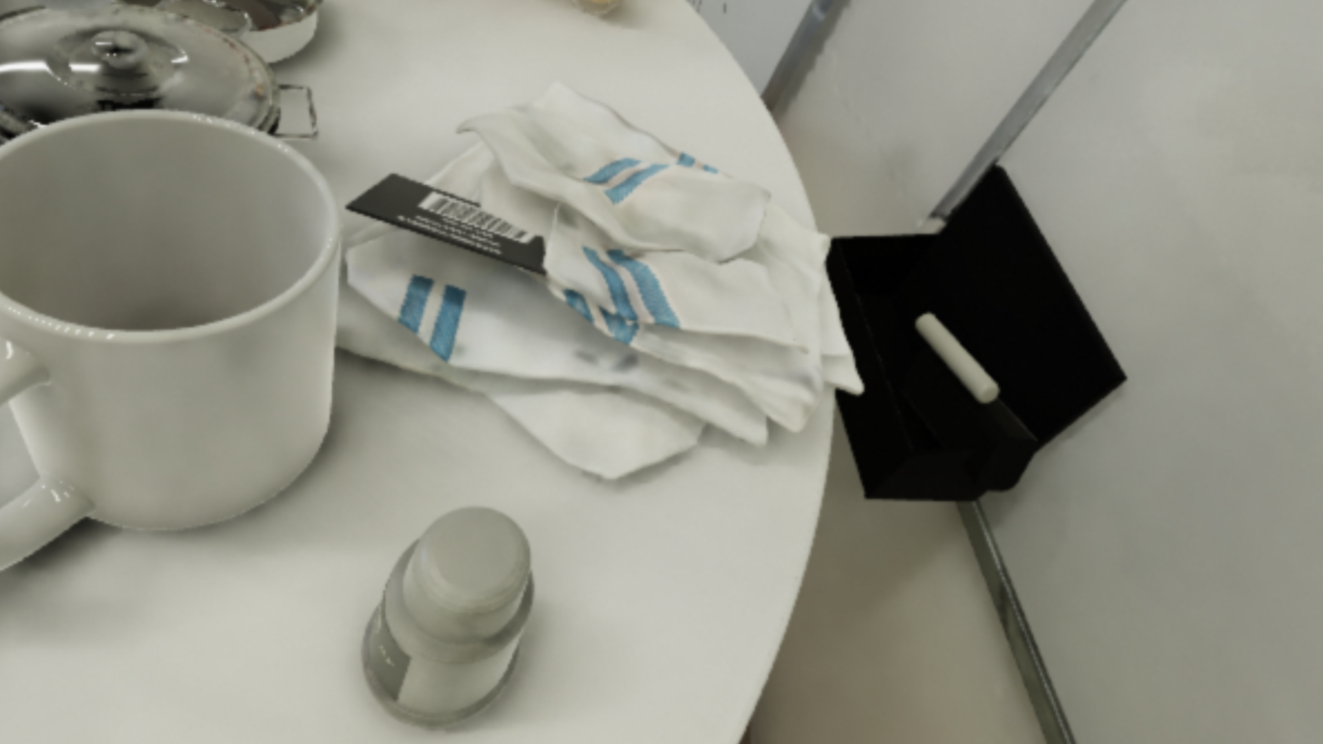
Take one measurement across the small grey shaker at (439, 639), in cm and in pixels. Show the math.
Physical size ≈ 4.5 cm
Opposite edges: (370, 618), (516, 662)
Size in pixels = √((516 − 370)² + (662 − 618)²) = 152 px
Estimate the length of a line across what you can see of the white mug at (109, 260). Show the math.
Physical size ≈ 11.5 cm
Opposite edges: (93, 518), (119, 111)
Size in pixels = √((119 − 93)² + (518 − 111)²) = 408 px
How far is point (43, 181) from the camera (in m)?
0.21
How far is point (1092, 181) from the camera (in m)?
0.54
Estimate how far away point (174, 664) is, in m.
0.22
